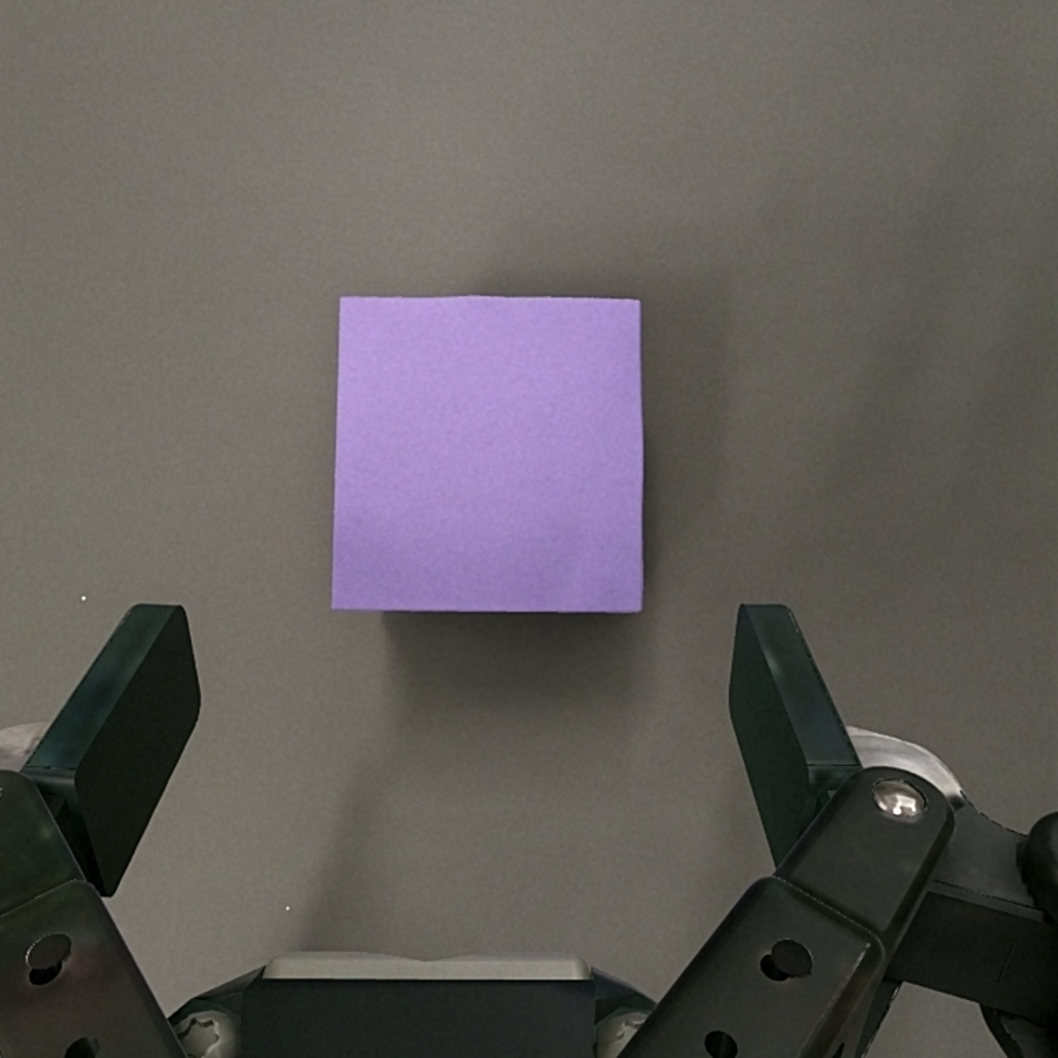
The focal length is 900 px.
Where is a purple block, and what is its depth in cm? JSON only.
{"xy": [529, 404], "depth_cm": 17.8}
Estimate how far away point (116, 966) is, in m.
0.075
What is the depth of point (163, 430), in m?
0.237
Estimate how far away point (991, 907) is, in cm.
9.3
